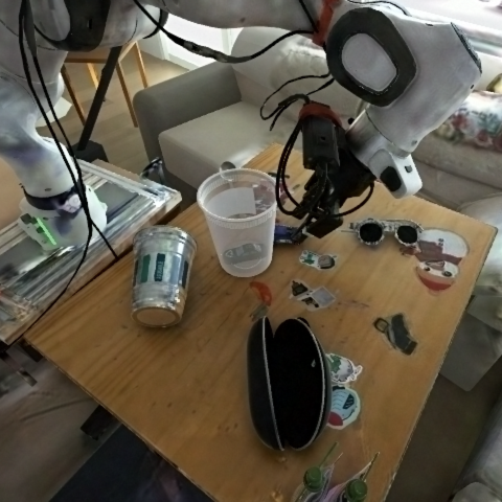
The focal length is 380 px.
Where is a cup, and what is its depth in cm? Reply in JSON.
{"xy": [153, 268], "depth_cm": 52.1}
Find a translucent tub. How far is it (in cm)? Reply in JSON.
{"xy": [247, 240], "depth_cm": 53.8}
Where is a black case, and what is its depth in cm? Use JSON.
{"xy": [277, 394], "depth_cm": 48.1}
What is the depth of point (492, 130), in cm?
148.9
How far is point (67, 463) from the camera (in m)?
1.26
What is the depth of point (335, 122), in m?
0.53
